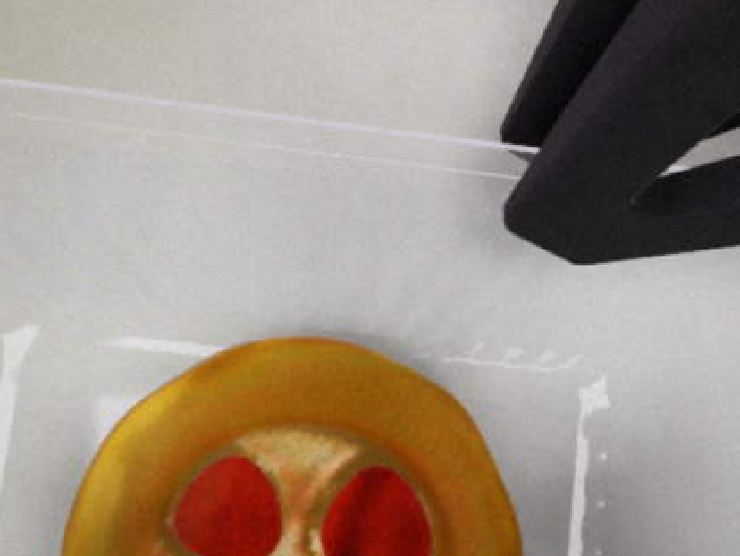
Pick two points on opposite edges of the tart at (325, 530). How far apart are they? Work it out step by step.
Physical span ≈ 7.1 cm
Opposite edges: (64, 530), (520, 530)
Span in pixels = 520 - 64 = 456 px
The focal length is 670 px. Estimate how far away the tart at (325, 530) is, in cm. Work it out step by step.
Distance = focal length × physical span / span in pixels = 670 × 7.1 / 456 = 10.4 cm
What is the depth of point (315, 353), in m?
0.109
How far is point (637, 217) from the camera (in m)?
0.075
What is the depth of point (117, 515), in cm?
10.2
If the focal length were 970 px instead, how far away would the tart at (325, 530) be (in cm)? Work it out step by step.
Distance = focal length × physical span / span in pixels = 970 × 7.1 / 456 = 15.1 cm
